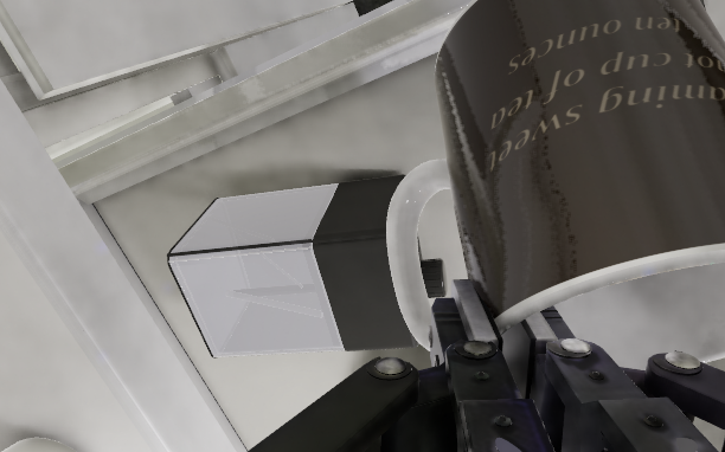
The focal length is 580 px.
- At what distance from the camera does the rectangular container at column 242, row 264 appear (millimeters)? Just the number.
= 341
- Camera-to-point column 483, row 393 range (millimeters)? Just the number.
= 105
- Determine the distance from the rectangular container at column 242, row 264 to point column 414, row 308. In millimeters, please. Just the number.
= 161
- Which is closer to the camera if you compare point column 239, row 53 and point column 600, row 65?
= point column 600, row 65
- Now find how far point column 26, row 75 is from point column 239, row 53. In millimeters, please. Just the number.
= 204
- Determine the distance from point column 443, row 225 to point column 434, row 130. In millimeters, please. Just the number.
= 66
